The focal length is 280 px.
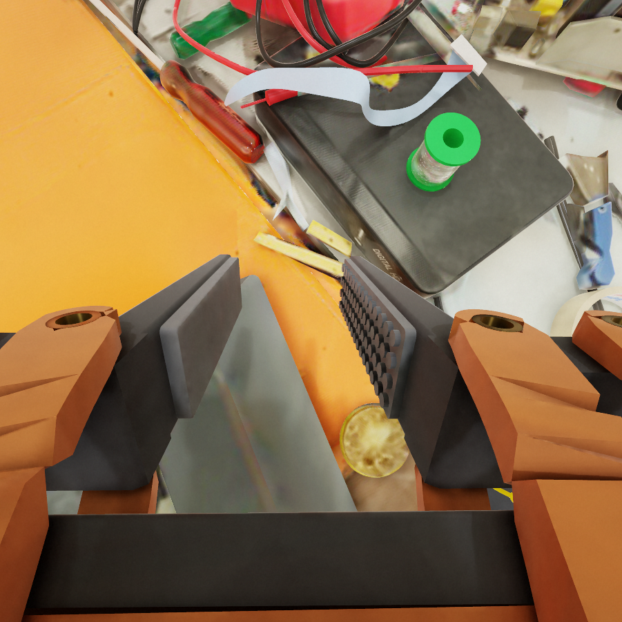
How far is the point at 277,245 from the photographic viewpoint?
0.231 meters

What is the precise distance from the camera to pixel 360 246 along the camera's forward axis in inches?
9.01

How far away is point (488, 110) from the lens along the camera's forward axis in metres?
0.224

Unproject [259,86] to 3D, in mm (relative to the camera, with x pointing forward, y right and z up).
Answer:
(187, -33, 142)

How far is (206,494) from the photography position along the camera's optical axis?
0.163m

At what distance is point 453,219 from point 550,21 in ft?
0.713

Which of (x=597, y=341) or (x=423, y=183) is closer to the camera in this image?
(x=597, y=341)

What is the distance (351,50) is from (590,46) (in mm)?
197

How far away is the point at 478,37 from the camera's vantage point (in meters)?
0.271

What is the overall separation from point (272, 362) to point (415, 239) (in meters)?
0.130

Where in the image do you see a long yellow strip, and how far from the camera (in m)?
(329, 269), 0.231 m

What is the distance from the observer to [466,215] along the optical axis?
209mm

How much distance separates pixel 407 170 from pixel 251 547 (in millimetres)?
234

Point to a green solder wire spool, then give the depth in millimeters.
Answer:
(438, 146), 182 millimeters

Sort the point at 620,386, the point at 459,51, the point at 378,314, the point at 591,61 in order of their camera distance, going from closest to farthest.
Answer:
the point at 620,386
the point at 378,314
the point at 459,51
the point at 591,61

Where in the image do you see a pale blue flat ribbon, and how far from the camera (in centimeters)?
(289,78), 17.3 centimeters

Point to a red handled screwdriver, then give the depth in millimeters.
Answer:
[216, 113], 228 millimeters

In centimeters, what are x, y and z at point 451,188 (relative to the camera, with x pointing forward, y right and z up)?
(21.1, 9.9, 8.6)

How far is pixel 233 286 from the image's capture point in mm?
95

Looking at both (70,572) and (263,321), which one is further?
(263,321)

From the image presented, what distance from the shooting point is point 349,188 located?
205 mm
